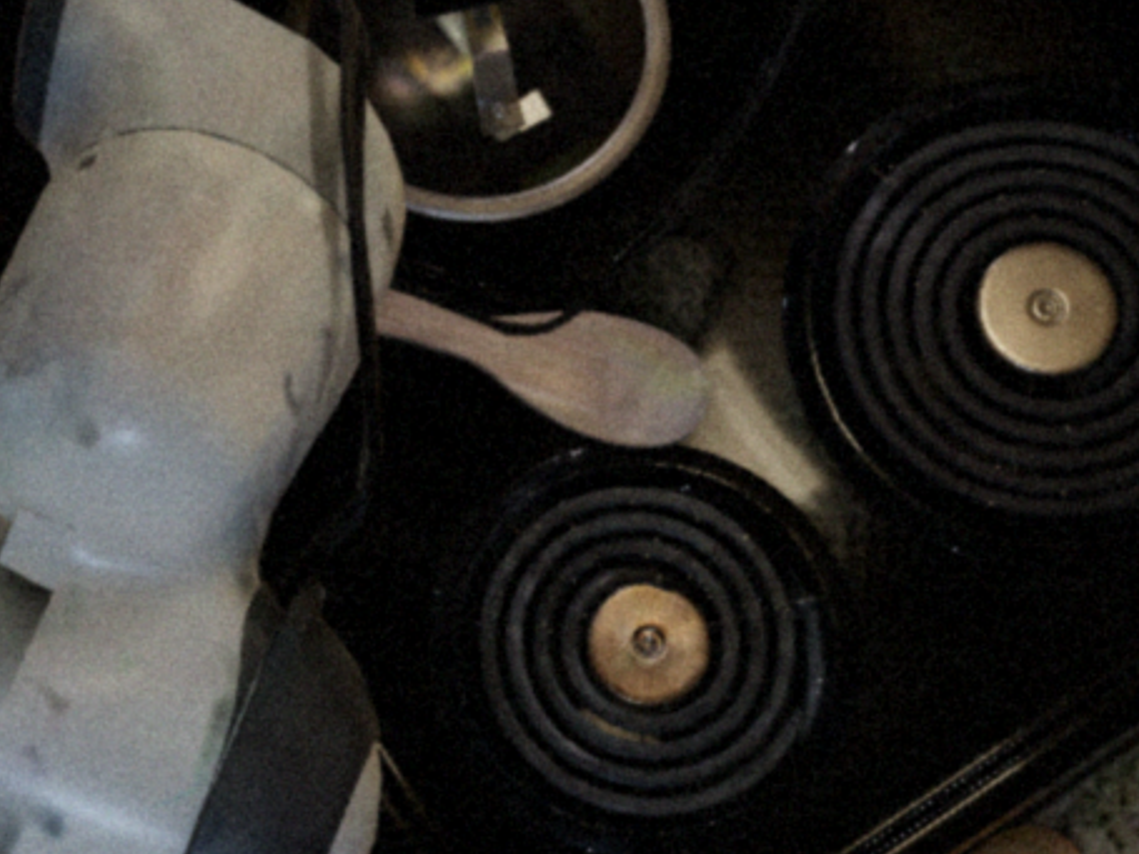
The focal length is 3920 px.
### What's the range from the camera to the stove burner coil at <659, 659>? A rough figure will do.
170 cm, roughly.

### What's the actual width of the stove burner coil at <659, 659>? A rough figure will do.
Close to 14 cm.

